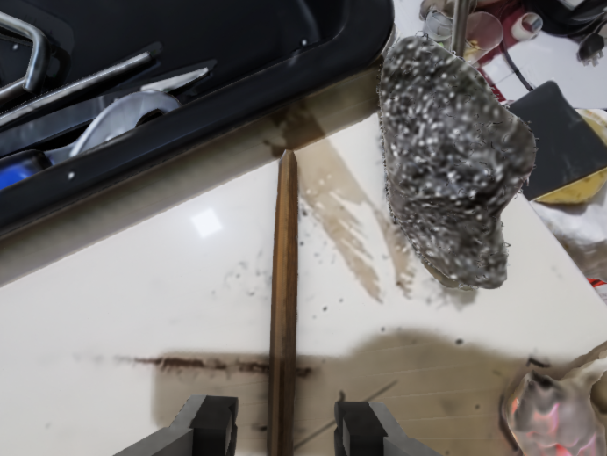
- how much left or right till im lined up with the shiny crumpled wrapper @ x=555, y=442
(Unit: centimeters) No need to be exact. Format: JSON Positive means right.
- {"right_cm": 13}
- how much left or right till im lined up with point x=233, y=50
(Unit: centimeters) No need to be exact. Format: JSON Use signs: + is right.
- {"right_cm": -3}
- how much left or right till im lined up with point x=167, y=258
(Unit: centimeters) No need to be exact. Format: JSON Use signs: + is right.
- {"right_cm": -7}
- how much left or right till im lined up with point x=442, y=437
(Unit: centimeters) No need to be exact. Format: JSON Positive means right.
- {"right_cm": 8}
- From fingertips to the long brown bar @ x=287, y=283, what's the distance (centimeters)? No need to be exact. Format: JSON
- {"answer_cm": 6}
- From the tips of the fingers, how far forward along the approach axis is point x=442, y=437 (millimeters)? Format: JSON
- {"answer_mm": 50}
